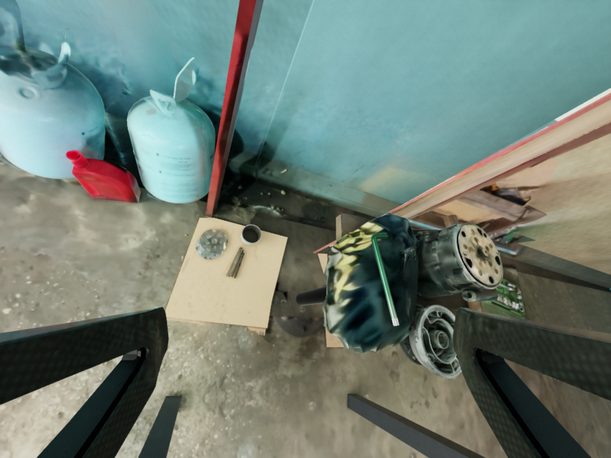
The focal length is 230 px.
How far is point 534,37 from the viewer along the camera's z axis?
534mm

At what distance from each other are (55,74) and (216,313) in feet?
2.461

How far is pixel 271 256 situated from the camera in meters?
0.921

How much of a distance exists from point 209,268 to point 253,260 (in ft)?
0.530

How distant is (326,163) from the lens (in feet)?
3.281

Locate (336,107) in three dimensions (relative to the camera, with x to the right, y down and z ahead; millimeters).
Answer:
(103, -402, 741)

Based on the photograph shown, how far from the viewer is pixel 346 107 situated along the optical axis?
0.740m

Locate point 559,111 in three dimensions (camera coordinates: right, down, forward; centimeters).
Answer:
(78.5, -36.2, 69.5)

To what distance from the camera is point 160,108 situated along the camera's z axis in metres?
0.576

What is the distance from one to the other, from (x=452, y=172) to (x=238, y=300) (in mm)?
1034

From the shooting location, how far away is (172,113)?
0.595m

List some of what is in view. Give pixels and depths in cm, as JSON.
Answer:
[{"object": "red oil bottle", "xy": [117, 179], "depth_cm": 65.2}, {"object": "cardboard sheet", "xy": [256, 287], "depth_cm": 85.7}, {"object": "green hex key", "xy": [383, 279], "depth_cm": 32.7}, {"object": "light blue gas cylinder", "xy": [164, 147], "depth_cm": 60.9}]

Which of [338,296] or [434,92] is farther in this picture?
[434,92]

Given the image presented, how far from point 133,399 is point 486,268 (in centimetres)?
43.6

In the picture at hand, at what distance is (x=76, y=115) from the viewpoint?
550 mm

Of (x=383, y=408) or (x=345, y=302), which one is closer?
(x=345, y=302)

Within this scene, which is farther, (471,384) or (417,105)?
(417,105)

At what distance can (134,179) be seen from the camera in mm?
719
